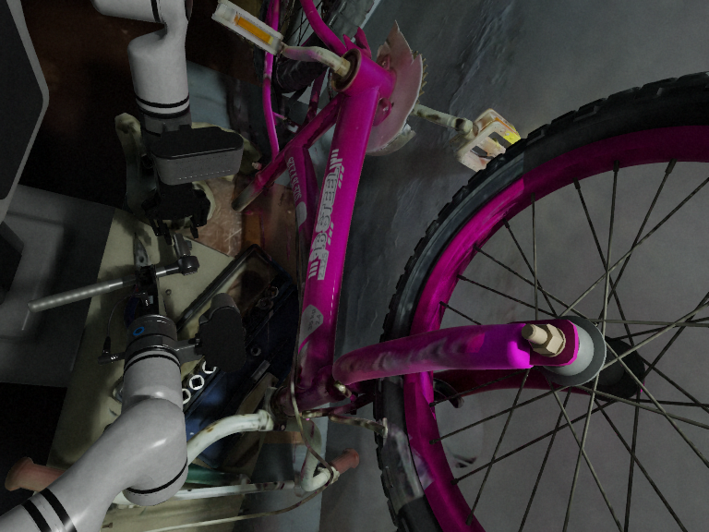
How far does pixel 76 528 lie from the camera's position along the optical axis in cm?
29.5

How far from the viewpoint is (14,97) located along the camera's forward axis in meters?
0.359

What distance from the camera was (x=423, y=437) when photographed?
347mm

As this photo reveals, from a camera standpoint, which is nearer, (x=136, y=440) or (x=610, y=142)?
(x=610, y=142)

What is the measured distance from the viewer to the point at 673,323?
22.7 centimetres

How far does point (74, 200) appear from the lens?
1108mm

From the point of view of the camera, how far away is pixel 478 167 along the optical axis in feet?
1.882

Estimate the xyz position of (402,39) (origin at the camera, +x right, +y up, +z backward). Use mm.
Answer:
(65, 306, -549)

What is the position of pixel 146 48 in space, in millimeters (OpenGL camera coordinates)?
(-213, 223, -418)

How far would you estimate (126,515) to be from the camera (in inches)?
24.13

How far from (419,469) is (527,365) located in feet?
0.470

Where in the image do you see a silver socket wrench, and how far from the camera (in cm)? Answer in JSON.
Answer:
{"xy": [123, 281], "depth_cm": 60.2}

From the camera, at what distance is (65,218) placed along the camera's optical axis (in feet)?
3.549

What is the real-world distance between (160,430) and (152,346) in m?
0.139

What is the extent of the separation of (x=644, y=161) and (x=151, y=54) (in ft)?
1.502

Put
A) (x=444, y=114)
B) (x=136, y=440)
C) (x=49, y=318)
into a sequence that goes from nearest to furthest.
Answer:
(x=136, y=440) < (x=444, y=114) < (x=49, y=318)

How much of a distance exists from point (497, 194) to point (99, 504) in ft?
1.344

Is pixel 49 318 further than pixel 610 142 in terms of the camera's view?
Yes
